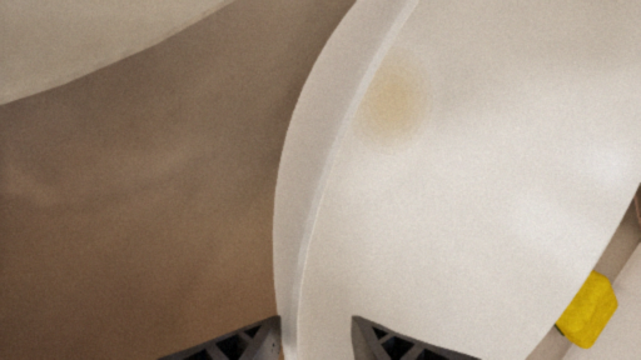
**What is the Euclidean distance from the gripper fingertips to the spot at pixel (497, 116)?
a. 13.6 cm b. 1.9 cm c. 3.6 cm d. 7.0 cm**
a. 13.6 cm

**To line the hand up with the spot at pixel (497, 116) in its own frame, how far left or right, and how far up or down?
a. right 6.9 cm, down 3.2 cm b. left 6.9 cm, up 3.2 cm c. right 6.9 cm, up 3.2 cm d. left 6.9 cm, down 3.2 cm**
c. right 6.9 cm, up 3.2 cm

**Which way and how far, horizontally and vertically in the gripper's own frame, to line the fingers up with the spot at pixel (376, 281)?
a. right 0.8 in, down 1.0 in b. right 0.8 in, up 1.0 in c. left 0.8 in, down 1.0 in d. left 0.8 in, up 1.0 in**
a. right 0.8 in, down 1.0 in

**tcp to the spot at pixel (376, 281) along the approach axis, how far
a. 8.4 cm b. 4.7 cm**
a. 8.4 cm

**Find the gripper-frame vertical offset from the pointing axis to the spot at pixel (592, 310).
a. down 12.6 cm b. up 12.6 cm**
a. down 12.6 cm

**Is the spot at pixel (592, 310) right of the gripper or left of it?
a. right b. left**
a. right

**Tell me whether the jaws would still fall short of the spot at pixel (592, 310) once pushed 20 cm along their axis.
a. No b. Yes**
b. Yes

